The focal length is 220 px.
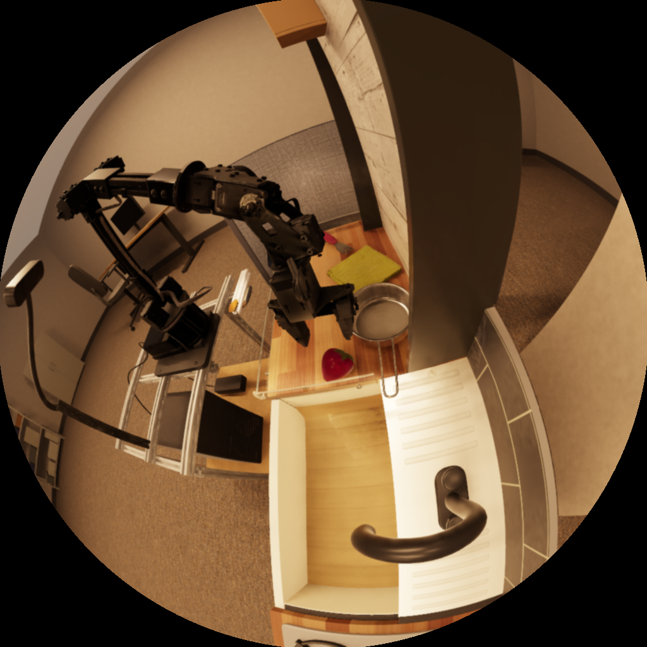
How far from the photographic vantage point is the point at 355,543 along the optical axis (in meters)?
0.089

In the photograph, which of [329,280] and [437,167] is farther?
[329,280]

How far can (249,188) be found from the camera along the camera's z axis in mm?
144

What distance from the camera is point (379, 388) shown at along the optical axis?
0.979ft

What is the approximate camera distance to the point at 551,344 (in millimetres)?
455

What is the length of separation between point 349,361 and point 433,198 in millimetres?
207

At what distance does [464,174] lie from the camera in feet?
0.264

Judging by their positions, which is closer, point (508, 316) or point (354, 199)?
point (354, 199)

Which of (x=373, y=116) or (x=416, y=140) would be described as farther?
(x=373, y=116)

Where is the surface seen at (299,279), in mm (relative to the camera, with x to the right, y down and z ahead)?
(-20, -37, 184)

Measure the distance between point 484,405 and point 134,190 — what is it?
45.0 centimetres

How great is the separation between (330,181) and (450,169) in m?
0.457

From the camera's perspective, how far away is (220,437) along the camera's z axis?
1.555ft

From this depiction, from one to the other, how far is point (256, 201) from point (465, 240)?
14.7 cm

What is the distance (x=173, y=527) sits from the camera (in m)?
0.619

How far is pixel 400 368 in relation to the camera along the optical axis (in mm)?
268

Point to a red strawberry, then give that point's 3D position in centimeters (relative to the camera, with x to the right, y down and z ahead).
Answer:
(333, 370), at (1.2, 5.6, 26.4)

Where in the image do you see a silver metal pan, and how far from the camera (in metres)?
[379,304], 0.333 metres

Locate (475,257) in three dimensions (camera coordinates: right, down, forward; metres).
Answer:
(0.103, -0.045, 0.124)
